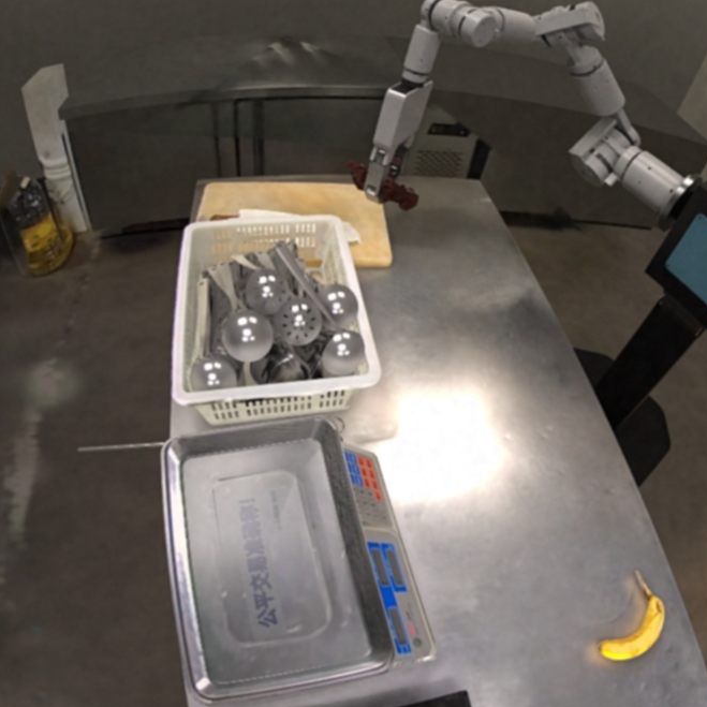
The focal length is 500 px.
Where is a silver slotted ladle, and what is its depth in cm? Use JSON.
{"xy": [311, 334], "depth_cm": 73.5}
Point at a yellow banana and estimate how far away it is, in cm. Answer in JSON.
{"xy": [654, 627], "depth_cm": 68.2}
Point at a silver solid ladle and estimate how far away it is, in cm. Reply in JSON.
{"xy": [348, 342], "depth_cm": 72.3}
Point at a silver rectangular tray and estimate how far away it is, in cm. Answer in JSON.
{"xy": [307, 582], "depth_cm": 54.5}
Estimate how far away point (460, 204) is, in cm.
126.6
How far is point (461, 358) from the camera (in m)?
0.955
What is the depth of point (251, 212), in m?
1.002
